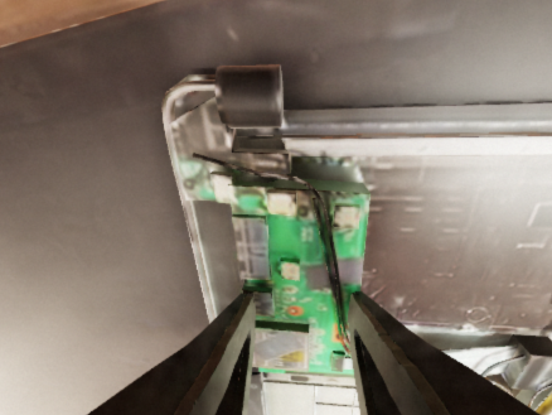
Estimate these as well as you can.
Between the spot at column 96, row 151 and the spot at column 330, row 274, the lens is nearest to the spot at column 330, row 274.
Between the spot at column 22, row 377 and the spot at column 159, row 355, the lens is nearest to the spot at column 159, row 355.
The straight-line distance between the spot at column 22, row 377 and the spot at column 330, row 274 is 0.254 metres.
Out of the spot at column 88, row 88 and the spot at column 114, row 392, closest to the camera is the spot at column 88, row 88.
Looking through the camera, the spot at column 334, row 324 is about 0.097 metres away.
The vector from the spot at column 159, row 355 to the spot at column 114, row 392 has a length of 0.067 metres.
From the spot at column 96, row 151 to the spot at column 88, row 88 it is 0.023 metres.
